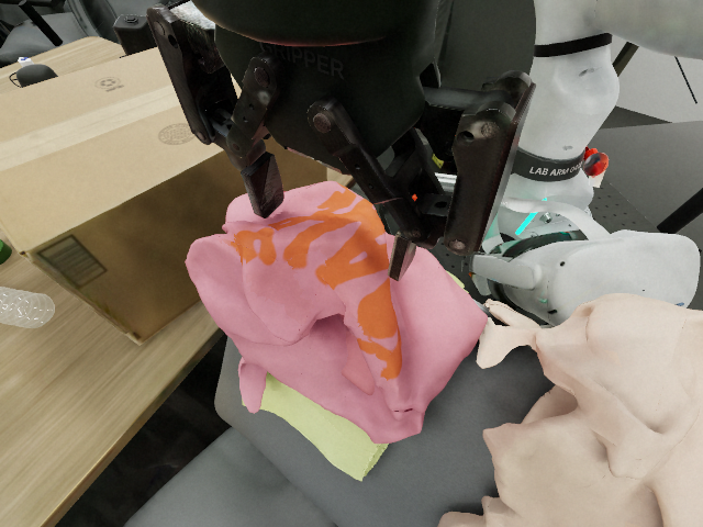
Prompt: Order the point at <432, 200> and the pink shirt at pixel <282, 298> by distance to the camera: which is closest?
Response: the point at <432, 200>

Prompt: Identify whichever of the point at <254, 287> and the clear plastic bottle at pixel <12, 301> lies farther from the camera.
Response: the clear plastic bottle at pixel <12, 301>

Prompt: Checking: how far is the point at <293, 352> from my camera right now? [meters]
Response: 0.250 m

